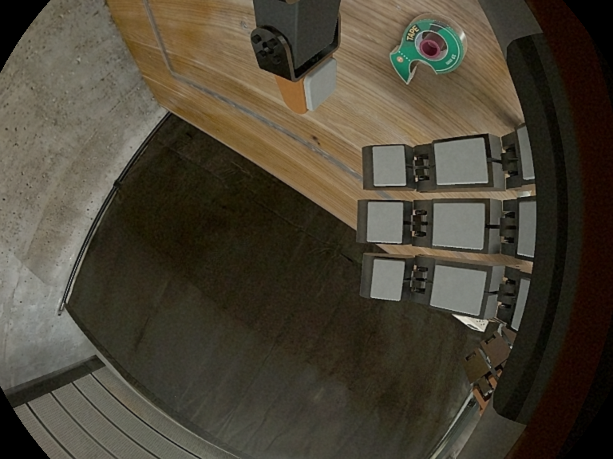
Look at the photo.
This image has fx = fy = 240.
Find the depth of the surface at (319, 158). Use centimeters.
46.6 cm
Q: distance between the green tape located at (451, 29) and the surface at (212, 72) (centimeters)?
42.9 cm
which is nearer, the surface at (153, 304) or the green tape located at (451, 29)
the green tape located at (451, 29)
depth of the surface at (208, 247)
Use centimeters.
67.2 cm
